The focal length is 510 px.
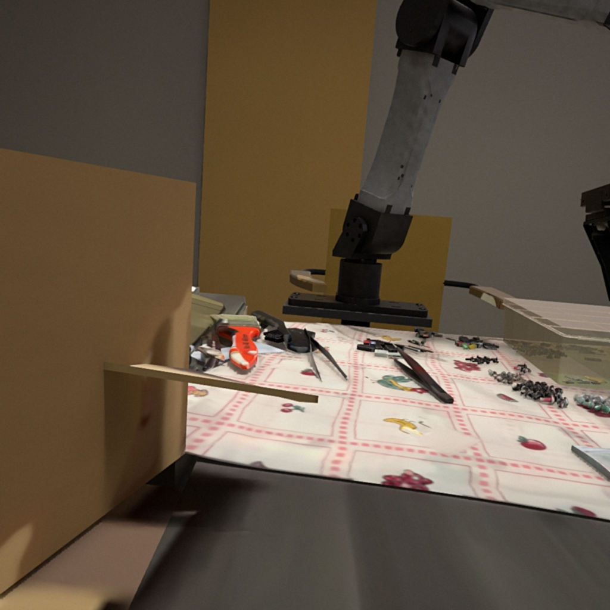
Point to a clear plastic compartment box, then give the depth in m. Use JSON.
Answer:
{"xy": [547, 346], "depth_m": 0.450}

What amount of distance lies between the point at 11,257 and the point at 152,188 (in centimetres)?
7.1

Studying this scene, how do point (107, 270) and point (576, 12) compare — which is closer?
point (107, 270)

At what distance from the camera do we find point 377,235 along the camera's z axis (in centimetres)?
67.5

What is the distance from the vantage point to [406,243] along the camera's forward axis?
1854mm

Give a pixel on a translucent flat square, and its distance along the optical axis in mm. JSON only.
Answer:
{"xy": [602, 457], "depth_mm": 282}

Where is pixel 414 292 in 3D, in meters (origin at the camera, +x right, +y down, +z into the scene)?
(0.406, -0.045, 1.879)

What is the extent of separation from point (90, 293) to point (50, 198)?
3.7 centimetres

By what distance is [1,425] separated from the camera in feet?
0.494

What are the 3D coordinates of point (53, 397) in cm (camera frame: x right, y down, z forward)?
(-8.4, 3.1, 16.9)

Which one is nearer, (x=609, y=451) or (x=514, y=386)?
(x=609, y=451)

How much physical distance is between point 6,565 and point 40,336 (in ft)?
0.238

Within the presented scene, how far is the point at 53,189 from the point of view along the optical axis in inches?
6.23

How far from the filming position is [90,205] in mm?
174

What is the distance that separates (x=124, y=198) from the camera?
7.50 inches

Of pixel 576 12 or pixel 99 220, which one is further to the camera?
pixel 576 12

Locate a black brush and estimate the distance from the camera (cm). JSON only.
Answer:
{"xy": [279, 337], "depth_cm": 47.9}

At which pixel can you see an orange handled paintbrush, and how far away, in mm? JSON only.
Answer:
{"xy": [224, 326], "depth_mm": 510}

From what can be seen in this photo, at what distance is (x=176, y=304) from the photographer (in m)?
0.234

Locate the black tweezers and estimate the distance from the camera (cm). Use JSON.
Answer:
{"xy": [429, 382], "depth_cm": 39.1}

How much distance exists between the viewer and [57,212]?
16.1cm

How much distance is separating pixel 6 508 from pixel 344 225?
0.603 metres
